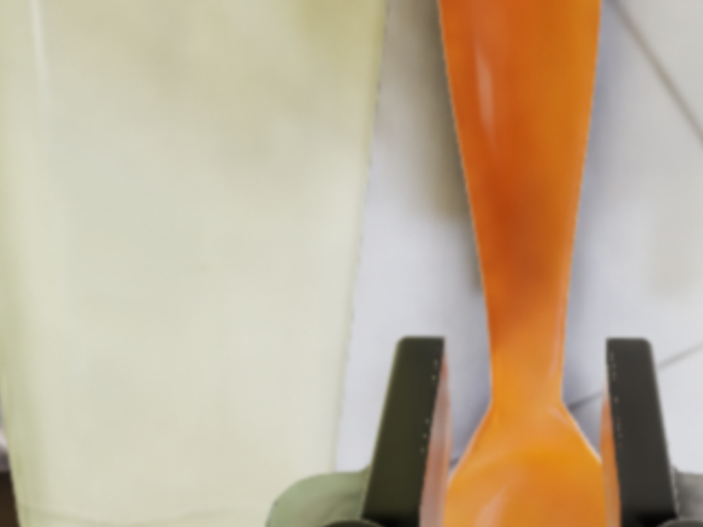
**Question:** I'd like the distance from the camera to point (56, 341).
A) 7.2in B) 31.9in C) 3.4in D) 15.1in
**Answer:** A) 7.2in

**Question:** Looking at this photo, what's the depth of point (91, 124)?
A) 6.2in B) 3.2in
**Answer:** A) 6.2in

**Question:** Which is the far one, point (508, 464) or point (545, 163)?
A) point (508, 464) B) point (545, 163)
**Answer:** A) point (508, 464)

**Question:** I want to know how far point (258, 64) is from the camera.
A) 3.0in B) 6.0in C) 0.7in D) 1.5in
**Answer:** B) 6.0in

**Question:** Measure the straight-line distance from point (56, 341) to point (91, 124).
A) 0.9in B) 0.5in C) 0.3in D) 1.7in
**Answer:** D) 1.7in

